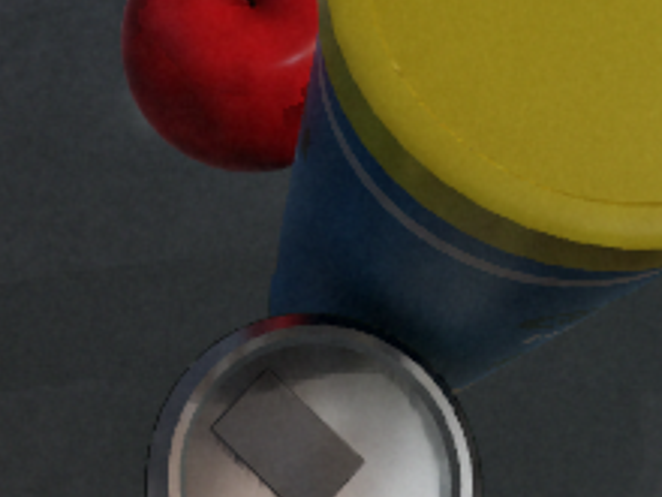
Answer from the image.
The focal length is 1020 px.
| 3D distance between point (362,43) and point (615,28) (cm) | 3.0 |
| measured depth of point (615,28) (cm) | 12.3 |
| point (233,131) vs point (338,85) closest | point (338,85) |
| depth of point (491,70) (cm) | 12.0 |
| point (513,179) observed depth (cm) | 11.5 |
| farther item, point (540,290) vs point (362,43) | point (540,290) |
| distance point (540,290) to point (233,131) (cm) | 14.0 |
